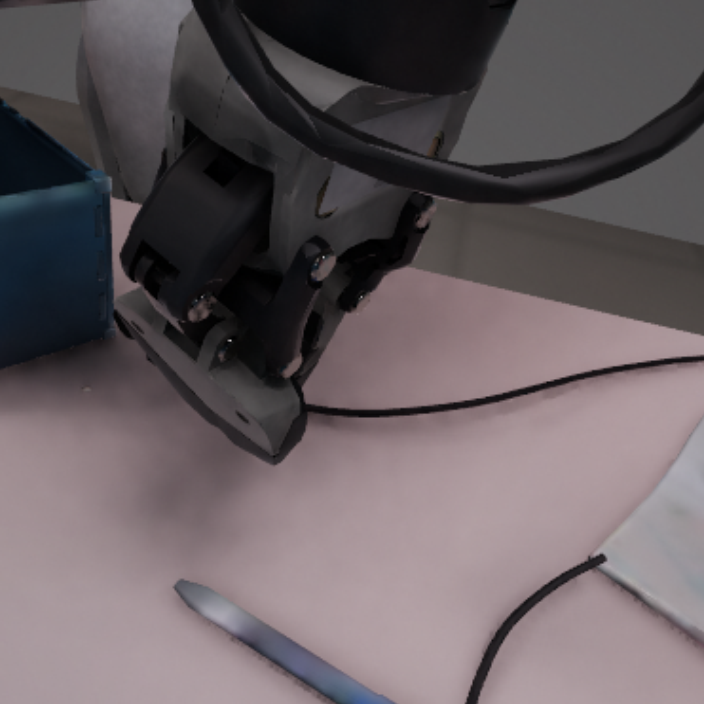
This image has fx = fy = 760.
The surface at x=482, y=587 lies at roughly 308 mm from the camera.
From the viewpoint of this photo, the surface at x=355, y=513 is 329 mm away.
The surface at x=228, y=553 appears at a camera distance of 301 mm.
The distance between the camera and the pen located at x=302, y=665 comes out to 257 mm.
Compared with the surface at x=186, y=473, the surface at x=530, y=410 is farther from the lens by 79 mm.
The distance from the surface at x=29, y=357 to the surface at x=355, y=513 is 179 mm.
